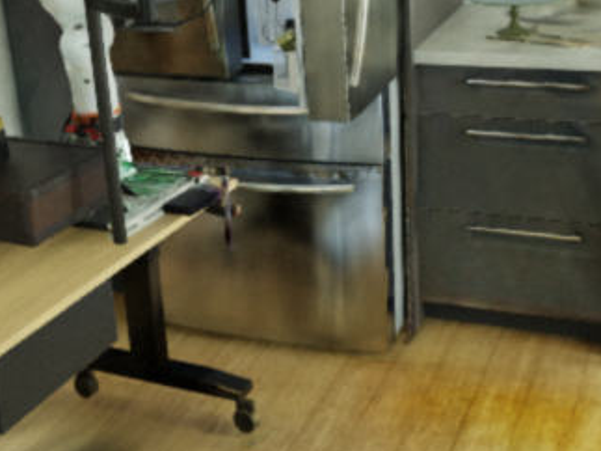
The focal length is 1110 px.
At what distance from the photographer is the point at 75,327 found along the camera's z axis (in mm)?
2414

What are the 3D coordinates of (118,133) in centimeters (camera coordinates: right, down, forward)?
(-45.0, -22.7, 272.3)

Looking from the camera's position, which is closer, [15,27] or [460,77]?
[460,77]

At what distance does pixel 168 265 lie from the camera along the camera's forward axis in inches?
140.30

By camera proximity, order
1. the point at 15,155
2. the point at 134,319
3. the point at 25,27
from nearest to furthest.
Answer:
the point at 15,155 < the point at 134,319 < the point at 25,27

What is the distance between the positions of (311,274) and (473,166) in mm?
579

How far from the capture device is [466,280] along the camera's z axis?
3466mm

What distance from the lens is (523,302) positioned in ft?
11.239

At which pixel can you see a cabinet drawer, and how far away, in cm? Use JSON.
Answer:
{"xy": [451, 179], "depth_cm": 335.4}

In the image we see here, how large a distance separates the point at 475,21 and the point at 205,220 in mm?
1051

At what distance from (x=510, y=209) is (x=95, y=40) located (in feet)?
4.979

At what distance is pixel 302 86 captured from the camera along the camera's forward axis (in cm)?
277.5

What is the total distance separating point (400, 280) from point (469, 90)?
2.113 ft

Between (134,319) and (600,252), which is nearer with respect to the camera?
(134,319)

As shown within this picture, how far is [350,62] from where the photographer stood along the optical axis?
8.867 ft

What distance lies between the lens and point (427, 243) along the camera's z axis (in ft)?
11.365

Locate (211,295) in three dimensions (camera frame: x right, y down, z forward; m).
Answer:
(-0.284, 0.222, 3.532)

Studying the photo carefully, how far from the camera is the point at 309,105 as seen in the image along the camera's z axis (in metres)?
2.758
